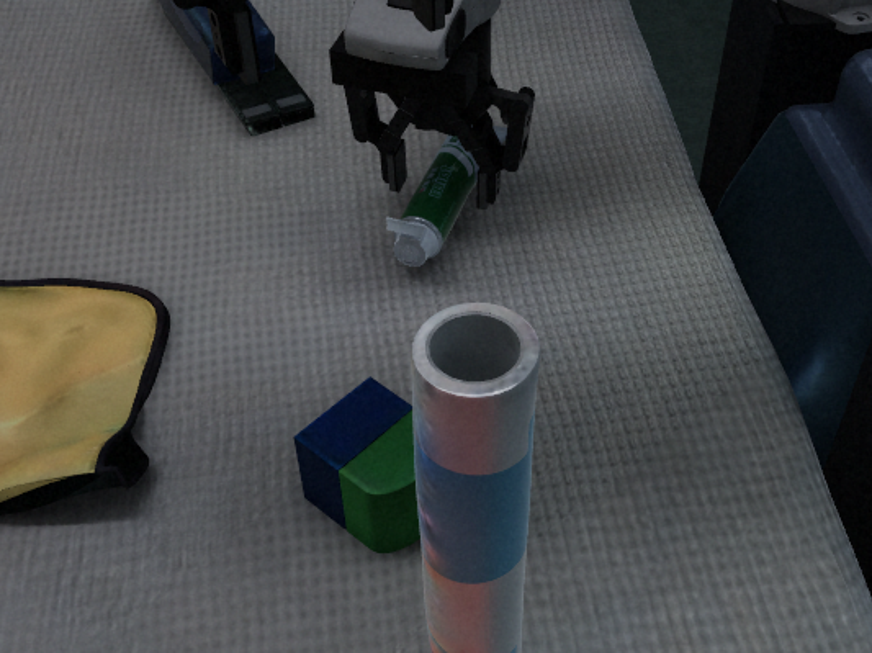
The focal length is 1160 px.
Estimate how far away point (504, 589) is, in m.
0.50
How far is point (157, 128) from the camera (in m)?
0.98
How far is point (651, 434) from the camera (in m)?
0.77
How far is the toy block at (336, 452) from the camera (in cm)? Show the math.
Real size ≈ 8.7 cm
Opposite edges: (309, 502), (376, 380)
Apparent size = √((376 - 309)² + (502 - 380)²) = 139 px
Distance = focal length · real size / apparent size = 1160 · 8.7 / 139 = 72.6 cm
